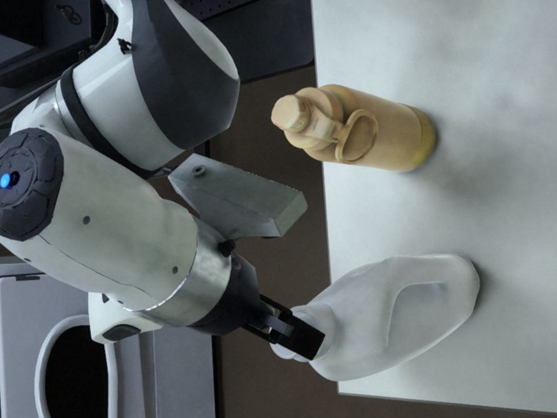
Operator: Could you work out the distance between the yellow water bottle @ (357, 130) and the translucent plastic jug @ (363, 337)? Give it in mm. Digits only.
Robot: 231
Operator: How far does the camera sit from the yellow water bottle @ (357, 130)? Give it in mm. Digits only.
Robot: 726
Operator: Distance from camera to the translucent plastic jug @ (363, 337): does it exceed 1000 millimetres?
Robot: no
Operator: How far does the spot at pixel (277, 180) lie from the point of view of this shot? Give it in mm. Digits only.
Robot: 2257
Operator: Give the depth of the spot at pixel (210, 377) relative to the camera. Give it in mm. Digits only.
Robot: 2334
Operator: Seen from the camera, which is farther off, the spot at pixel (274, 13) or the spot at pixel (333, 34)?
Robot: spot at pixel (274, 13)
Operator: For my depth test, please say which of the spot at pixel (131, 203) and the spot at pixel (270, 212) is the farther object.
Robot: spot at pixel (270, 212)
